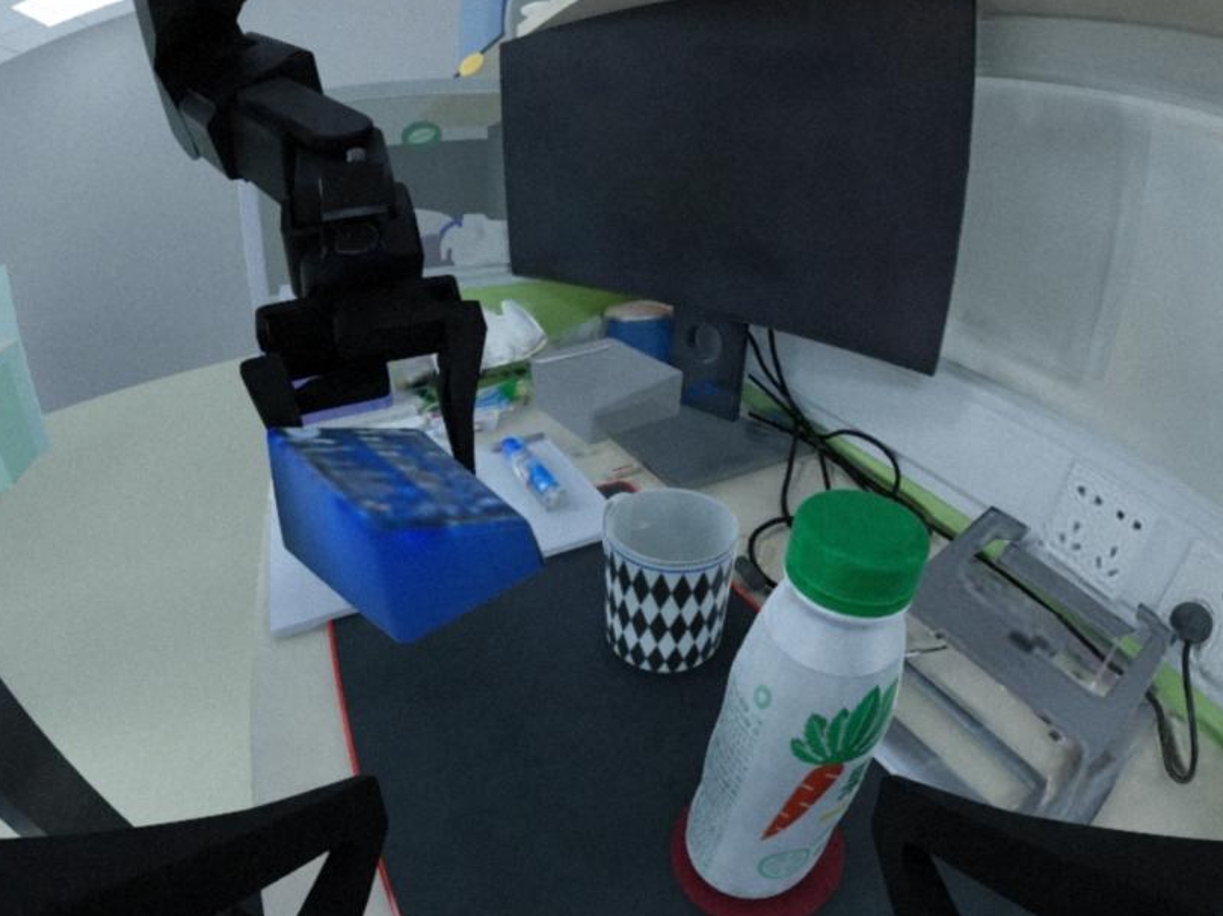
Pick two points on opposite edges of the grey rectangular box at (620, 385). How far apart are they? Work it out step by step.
True size ≈ 18.1 cm
Edges: (537, 406), (680, 371)
Size in the image = √((680 − 537)² + (406 − 371)²) = 147 px
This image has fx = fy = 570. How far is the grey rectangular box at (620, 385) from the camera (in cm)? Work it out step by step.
Distance = focal length × true size ÷ size in the image = 570 × 18.1 ÷ 147 = 70.2 cm
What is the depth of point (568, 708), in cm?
32.1
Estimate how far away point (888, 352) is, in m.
0.45
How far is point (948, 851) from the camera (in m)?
0.07
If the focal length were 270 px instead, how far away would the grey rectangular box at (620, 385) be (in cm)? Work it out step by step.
Distance = focal length × true size ÷ size in the image = 270 × 18.1 ÷ 147 = 33.2 cm
